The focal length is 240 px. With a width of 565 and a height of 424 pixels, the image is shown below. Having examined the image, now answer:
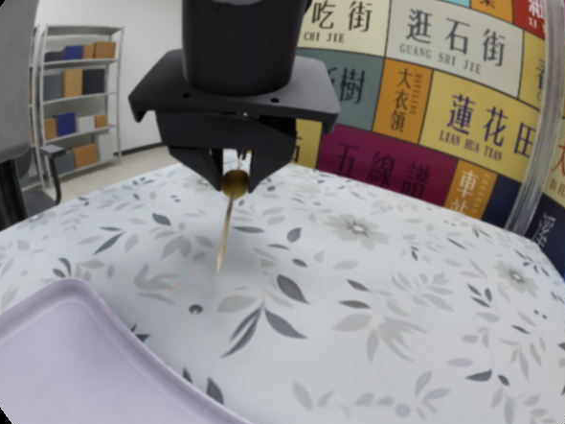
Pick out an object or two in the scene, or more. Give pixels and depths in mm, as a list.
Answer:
- olive (230, 179): 178 mm
- wooden skewer (222, 248): 113 mm

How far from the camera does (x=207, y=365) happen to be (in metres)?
0.110

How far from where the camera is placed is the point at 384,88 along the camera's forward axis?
42.4 centimetres

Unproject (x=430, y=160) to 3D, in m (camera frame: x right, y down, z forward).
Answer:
(0.309, -0.106, 0.431)

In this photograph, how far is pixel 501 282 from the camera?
18.5 cm

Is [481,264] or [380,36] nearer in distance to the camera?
[481,264]

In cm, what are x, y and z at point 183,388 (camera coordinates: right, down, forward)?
(-4.7, 8.4, 8.7)

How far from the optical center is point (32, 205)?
0.655m

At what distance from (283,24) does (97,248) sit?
225 mm

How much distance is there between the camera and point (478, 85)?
12.70 inches

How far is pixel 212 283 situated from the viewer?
0.168 m

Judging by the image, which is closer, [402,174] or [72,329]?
[72,329]

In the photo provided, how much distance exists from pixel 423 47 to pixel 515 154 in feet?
0.968

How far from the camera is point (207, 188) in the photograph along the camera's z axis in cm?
32.5

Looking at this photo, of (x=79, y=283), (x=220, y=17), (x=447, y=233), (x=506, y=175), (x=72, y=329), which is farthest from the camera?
(x=506, y=175)

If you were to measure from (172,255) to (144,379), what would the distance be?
0.113 metres

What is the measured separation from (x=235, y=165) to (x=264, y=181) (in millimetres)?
94

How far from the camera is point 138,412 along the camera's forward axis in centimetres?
7.2
